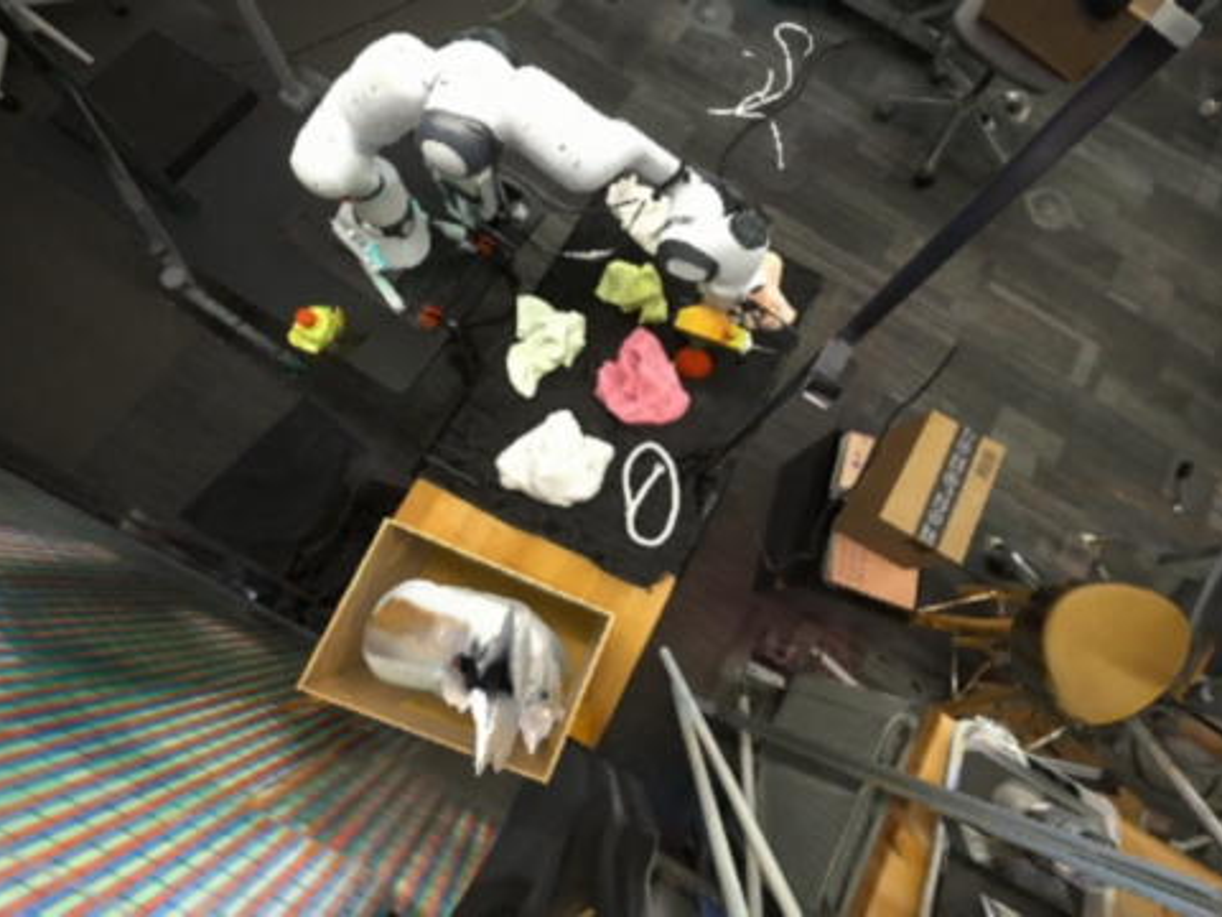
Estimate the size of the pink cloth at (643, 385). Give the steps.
Actual size ≈ 18.7 cm
Edge pixels: (617, 359), (676, 418)
Size in the image = √((676 - 617)² + (418 - 359)²) = 83 px
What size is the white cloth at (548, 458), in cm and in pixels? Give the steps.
Actual size ≈ 19.9 cm
Edge pixels: (521, 436), (592, 495)
Size in the image = √((592 - 521)² + (495 - 436)²) = 92 px
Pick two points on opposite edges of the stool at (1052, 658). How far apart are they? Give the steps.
Actual size ≈ 30.7 cm
Edge pixels: (1052, 583), (1052, 715)
Size in the image = 715 - 583 = 132 px
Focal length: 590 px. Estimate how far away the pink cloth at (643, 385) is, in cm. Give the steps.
Distance from the camera = focal length · actual size / size in the image = 590 · 18.7 / 83 = 132.9 cm
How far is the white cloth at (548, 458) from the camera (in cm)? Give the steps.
Distance from the camera = focal length · actual size / size in the image = 590 · 19.9 / 92 = 127.6 cm
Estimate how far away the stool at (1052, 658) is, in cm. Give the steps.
Distance from the camera = focal length · actual size / size in the image = 590 · 30.7 / 132 = 137.2 cm
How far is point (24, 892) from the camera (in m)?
0.553
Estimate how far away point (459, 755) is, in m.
1.482
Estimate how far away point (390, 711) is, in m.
0.904
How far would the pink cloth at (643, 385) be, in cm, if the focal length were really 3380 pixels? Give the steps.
Distance from the camera = focal length · actual size / size in the image = 3380 · 18.7 / 83 = 761.5 cm
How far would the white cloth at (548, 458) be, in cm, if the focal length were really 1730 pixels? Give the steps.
Distance from the camera = focal length · actual size / size in the image = 1730 · 19.9 / 92 = 374.2 cm
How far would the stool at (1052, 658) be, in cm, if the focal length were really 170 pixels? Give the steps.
Distance from the camera = focal length · actual size / size in the image = 170 · 30.7 / 132 = 39.5 cm
